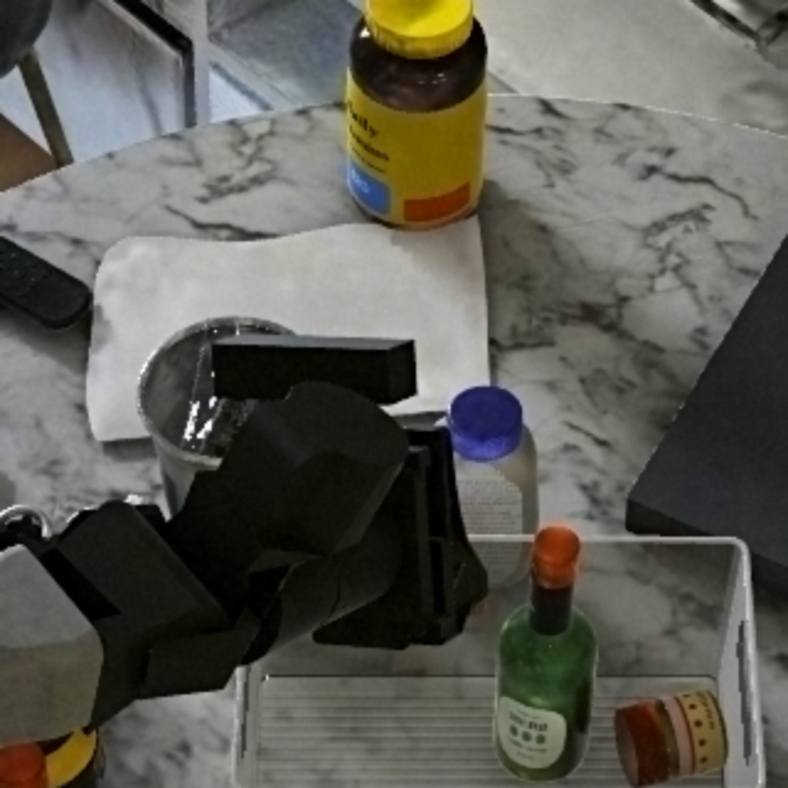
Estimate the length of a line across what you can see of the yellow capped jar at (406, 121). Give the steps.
Actual span ≈ 8.1 cm
Edge pixels: (347, 121), (485, 121)
Span in pixels = 485 - 347 = 138 px
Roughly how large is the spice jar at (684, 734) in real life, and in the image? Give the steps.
Actual span ≈ 6.0 cm
Edge pixels: (618, 750), (726, 725)
Span in pixels = √((726 - 618)² + (750 - 725)²) = 111 px
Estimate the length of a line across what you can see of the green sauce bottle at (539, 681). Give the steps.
Actual span ≈ 5.1 cm
Edge pixels: (495, 678), (595, 685)
Span in pixels = √((595 - 495)² + (685 - 678)²) = 100 px
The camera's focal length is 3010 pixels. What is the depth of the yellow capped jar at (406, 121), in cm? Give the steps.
Depth = focal length × actual span / span in pixels = 3010 × 8.1 / 138 = 176.7 cm
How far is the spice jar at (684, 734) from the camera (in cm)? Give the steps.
Depth = focal length × actual span / span in pixels = 3010 × 6.0 / 111 = 162.7 cm
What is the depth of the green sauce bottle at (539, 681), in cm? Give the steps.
Depth = focal length × actual span / span in pixels = 3010 × 5.1 / 100 = 153.5 cm
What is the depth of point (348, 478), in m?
1.252
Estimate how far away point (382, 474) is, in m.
1.259
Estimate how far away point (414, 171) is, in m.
1.778
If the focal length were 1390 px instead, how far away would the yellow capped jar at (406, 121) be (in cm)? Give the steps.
Depth = focal length × actual span / span in pixels = 1390 × 8.1 / 138 = 81.6 cm
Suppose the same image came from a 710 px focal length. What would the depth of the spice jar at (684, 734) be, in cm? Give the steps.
Depth = focal length × actual span / span in pixels = 710 × 6.0 / 111 = 38.4 cm
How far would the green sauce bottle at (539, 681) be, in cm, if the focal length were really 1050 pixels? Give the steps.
Depth = focal length × actual span / span in pixels = 1050 × 5.1 / 100 = 53.5 cm
